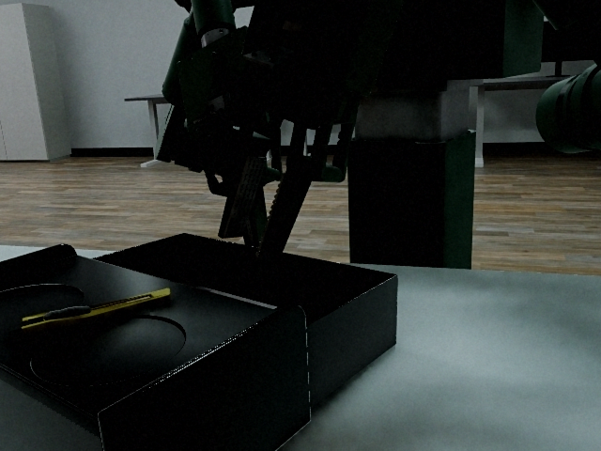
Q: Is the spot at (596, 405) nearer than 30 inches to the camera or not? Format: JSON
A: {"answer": true}
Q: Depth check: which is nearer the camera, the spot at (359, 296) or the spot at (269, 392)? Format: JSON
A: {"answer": "spot at (269, 392)"}
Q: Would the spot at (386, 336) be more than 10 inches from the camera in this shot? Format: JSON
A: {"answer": true}
